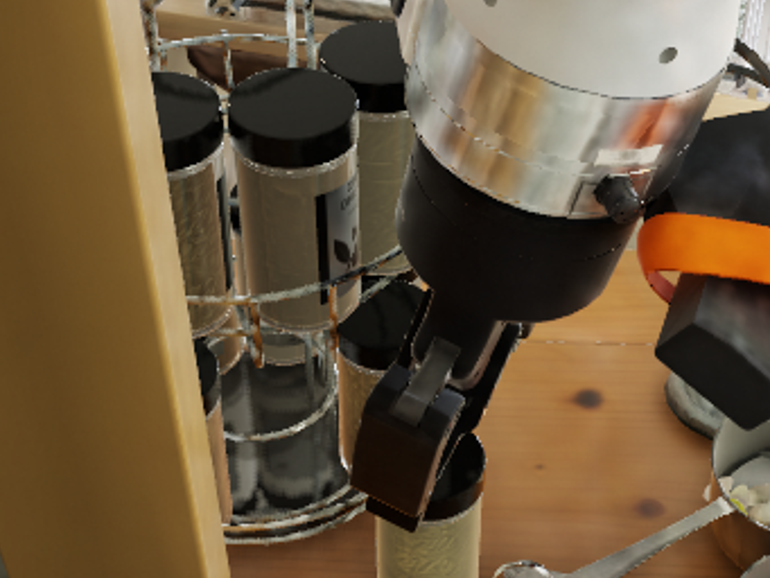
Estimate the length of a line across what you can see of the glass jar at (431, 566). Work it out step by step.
Actual span ≈ 4.2 cm
Opposite edges: (377, 566), (478, 566)
Span in the image = 478 - 377 = 101 px
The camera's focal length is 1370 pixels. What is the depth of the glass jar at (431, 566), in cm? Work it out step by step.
Distance from the camera = focal length × actual span / span in the image = 1370 × 4.2 / 101 = 57.0 cm
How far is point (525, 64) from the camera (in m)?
0.36
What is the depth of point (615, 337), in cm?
73.9
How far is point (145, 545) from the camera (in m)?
0.30
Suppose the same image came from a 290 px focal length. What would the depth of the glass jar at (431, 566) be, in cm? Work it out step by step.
Distance from the camera = focal length × actual span / span in the image = 290 × 4.2 / 101 = 12.1 cm
